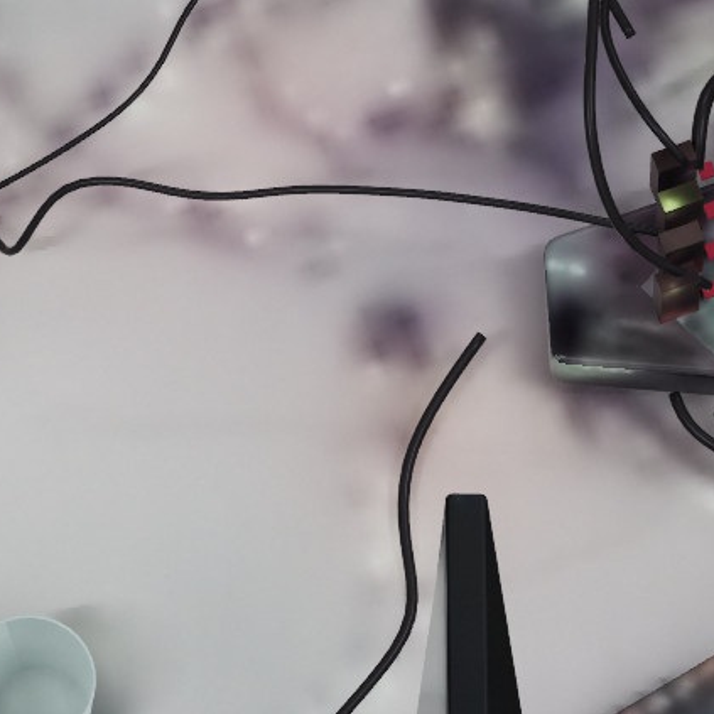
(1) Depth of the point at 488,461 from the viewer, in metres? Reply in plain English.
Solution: About 2.24 meters from the camera.
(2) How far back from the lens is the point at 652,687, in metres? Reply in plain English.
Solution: The depth is 2.21 meters.
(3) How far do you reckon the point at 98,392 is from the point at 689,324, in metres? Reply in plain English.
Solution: Just about 0.23 meters.
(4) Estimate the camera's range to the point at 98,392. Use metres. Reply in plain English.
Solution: The point at 98,392 sits about 2.25 meters away.
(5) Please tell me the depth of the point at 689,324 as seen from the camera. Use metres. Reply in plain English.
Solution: Estimated at 2.22 meters.
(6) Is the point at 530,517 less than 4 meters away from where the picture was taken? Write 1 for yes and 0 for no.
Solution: 1
